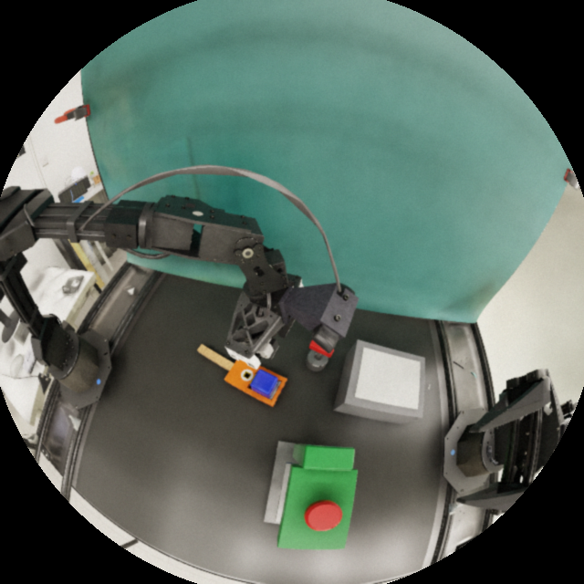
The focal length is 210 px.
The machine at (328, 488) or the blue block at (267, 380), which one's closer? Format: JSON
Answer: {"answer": "machine"}
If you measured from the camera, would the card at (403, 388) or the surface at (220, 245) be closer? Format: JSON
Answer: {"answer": "surface at (220, 245)"}
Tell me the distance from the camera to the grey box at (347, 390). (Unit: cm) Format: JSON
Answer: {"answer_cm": 32.6}
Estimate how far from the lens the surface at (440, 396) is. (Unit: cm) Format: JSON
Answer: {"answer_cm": 38.2}
